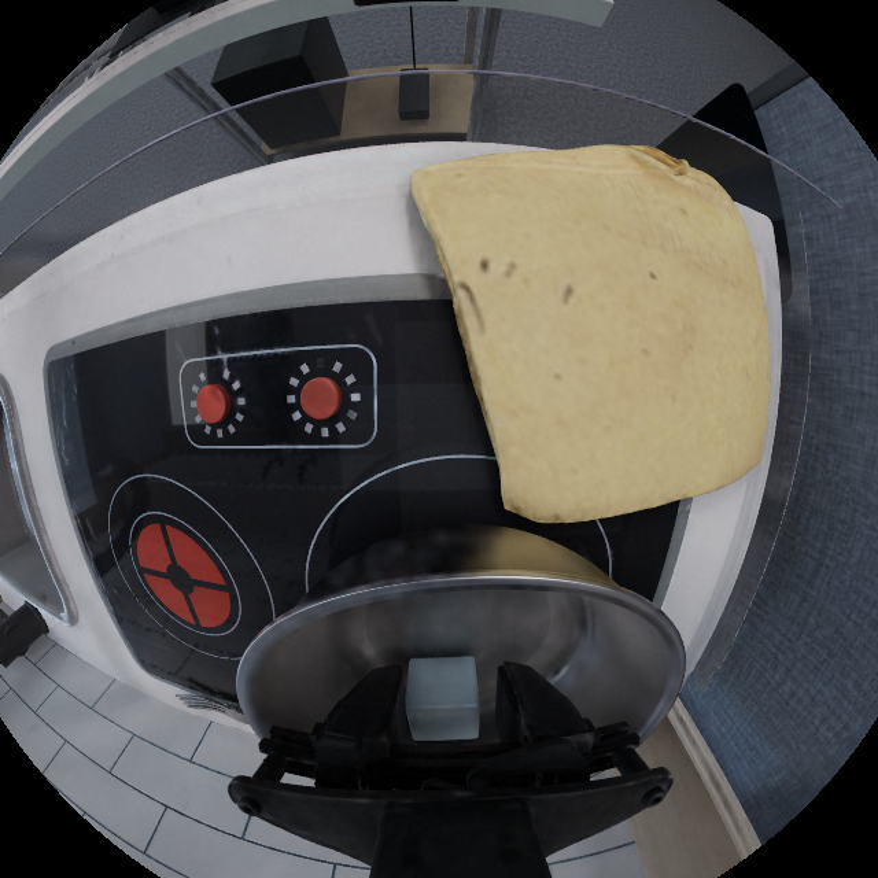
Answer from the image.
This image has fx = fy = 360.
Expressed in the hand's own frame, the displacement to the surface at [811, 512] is 21.6 cm to the right, 4.8 cm up and 1.3 cm forward.
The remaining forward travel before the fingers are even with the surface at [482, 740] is 0.7 cm.
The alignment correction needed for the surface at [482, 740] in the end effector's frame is 1.4 cm to the right and 3.2 cm down.
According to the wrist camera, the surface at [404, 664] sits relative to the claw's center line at 0.5 cm up.
